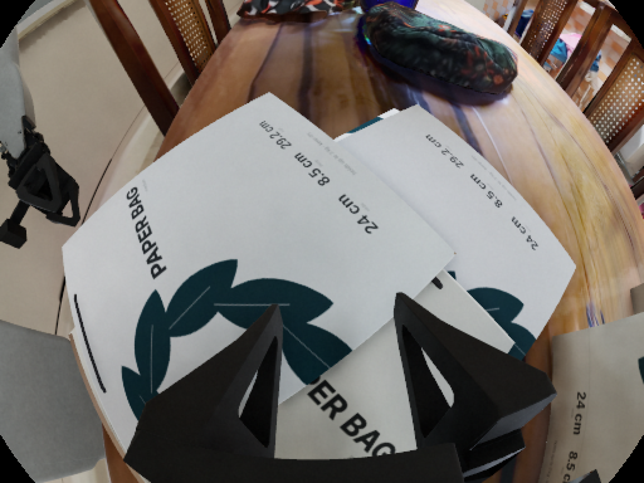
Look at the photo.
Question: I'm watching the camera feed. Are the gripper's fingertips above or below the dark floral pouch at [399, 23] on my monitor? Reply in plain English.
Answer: In the photo, the gripper's fingertips are below the dark floral pouch at [399, 23].

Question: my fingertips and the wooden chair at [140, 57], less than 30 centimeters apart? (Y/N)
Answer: N.

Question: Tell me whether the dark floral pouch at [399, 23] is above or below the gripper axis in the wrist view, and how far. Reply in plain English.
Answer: In the wrist camera image, the vertical offset of the dark floral pouch from the gripper's pointing line is 22.1 centimeters up.

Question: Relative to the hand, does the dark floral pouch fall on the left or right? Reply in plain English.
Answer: Measured against the claw, the dark floral pouch lies right.

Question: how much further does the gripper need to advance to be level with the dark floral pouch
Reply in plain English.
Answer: Moving straight along its axis, the tool tip reaches the level of the dark floral pouch after 28.6 centimeters.

